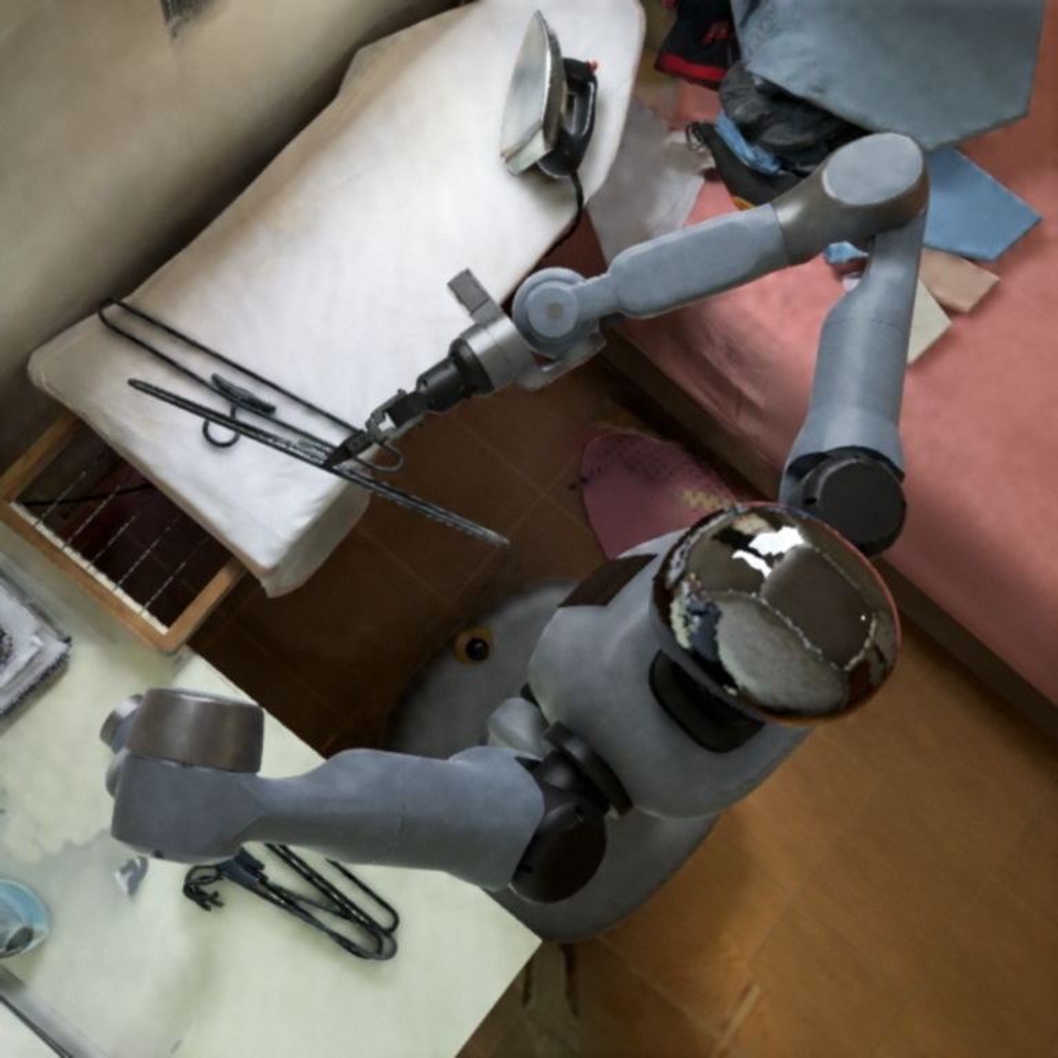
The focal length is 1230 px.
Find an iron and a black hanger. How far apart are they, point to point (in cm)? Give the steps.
Iron: pixel (526, 109), depth ~ 162.5 cm
Black hanger: pixel (225, 422), depth ~ 129.8 cm
Gap across the image ~ 54.5 cm
Depth gap = 162.5 - 129.8 = 32.7 cm
Straight-line distance = sqrt(gap across the image**2 + depth gap**2) = sqrt(54.5**2 + 32.7**2) = 63.6 cm
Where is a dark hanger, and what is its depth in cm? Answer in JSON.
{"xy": [232, 872], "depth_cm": 150.1}
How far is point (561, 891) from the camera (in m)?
1.055
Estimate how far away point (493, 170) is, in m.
1.674
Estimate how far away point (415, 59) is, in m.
1.693
